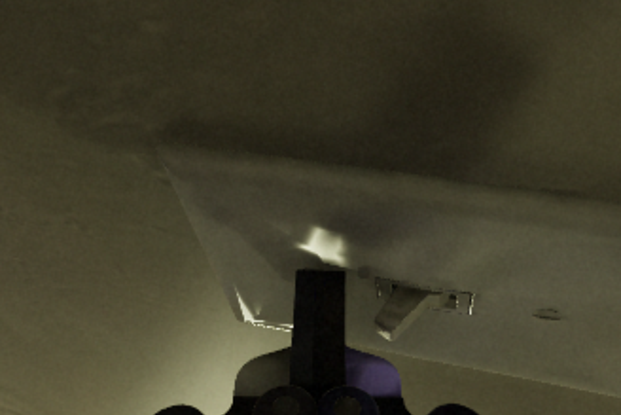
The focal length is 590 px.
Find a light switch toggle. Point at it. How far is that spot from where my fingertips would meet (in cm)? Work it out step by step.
Where the fingertips would meet: pixel (321, 298), depth ≈ 15.6 cm
Light switch toggle: pixel (390, 323), depth ≈ 14.4 cm
Ahead = object depth - fingertip depth = 14.4 - 15.6 = -1.2 cm
Right of the fingertips ≈ 1.7 cm
Down from the fingertips ≈ 0.5 cm
Straight-line distance = √(ahead² + right² + down²) = √((-1.2)² + 1.7² + 0.5²) = 2.1 cm
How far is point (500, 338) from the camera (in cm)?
15.8
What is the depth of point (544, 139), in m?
0.11
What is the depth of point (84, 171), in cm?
15.3
